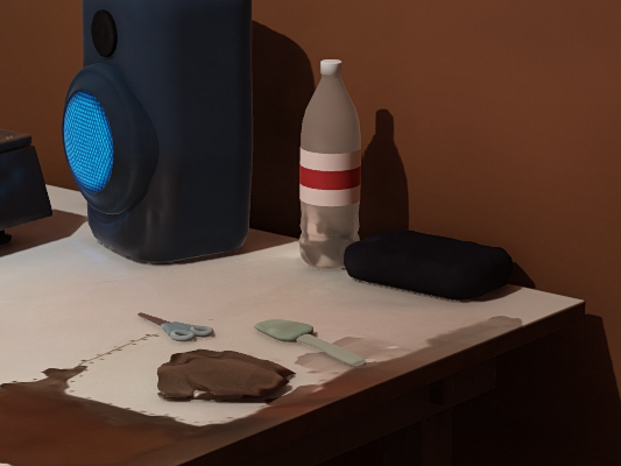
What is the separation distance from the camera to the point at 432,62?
335.1cm

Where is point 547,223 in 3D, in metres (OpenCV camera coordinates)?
(0.333, -0.014, 3.290)

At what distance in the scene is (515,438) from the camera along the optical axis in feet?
11.162

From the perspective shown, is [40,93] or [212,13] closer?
[212,13]

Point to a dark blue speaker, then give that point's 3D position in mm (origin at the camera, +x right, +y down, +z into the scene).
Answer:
(195, 136), at (-165, -137, 3337)

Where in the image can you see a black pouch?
(471, 279)

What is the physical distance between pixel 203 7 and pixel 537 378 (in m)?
0.713

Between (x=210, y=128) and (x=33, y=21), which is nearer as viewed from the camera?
(x=210, y=128)

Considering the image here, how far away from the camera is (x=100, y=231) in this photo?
3.453 meters

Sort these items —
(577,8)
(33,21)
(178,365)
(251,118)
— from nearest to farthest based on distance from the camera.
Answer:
(178,365), (577,8), (251,118), (33,21)

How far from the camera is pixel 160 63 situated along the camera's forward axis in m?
3.292

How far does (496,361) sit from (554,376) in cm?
9.7

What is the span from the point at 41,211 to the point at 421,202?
56.5 centimetres

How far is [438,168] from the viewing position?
11.102ft

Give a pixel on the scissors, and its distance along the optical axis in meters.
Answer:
(185,334), 3.067 meters

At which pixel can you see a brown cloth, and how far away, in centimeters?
(234, 375), 283.6 centimeters

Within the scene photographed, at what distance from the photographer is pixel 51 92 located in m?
3.827

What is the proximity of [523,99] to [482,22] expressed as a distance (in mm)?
123

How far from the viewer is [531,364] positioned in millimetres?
3357

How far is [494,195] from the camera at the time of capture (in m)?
3.334

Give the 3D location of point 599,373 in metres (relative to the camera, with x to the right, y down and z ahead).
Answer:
(0.406, 0.197, 3.289)

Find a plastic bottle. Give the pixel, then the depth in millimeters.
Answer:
(327, 210), 3340 millimeters
